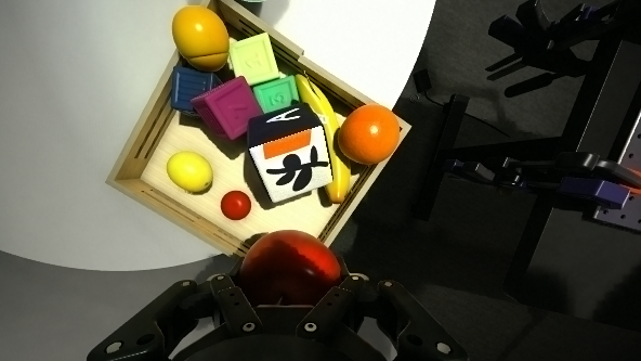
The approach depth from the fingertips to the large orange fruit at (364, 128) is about 6 centimeters.
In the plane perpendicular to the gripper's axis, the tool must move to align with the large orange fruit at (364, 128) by 8 centimeters right and 13 centimeters up.
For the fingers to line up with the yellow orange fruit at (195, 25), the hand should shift 10 centimeters left.
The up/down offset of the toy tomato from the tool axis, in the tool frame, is 4 centimeters up.
